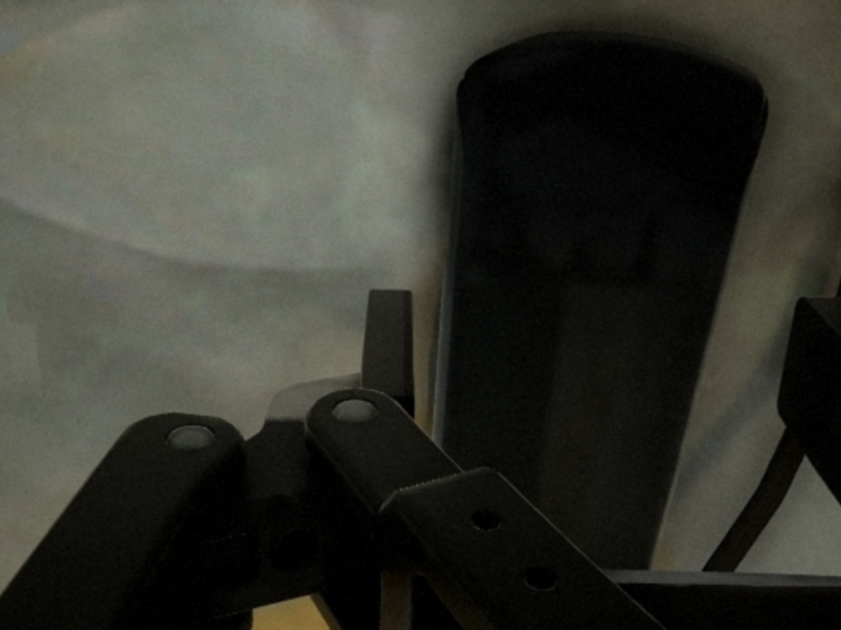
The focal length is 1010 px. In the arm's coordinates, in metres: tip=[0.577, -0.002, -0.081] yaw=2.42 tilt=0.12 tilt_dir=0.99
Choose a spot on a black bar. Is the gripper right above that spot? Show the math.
Black bar: at (590, 395)
Where the gripper would land: (587, 324)
Gap right in the image ≈ 0.003 m
Gap up in the image ≈ -0.015 m
Image right, in the arm's axes = (cos(yaw), sin(yaw)) = (cos(2.42), sin(2.42)) = (-0.751, 0.661)
Image up, in the arm's axes = (-sin(yaw), cos(yaw)) = (-0.661, -0.751)
Move = gap right · image right + gap up · image up = 0.003 · (-0.751, 0.661) + (-0.015) · (-0.661, -0.751) = (0.008, 0.013) m
Goal = tip + move = (0.577, -0.002) + (0.008, 0.013) = (0.585, 0.011) m
Distance to move = √(0.008² + 0.013²) = 0.015 m
Lined up (within 0.02 m)? 0.015 < 0.02, so yes
